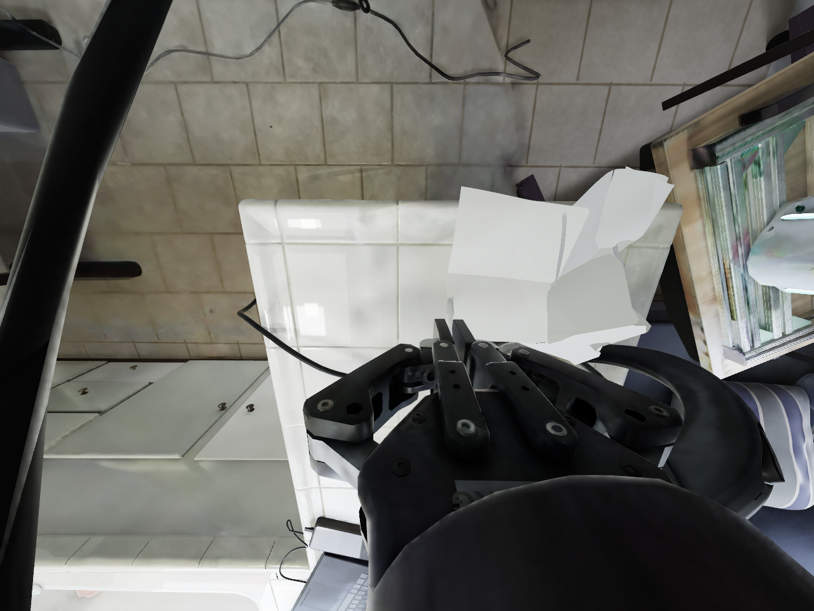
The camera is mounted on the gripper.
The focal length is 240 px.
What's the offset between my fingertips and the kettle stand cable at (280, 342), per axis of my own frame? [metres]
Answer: 0.208 to the left; 0.088 down; 0.153 forward
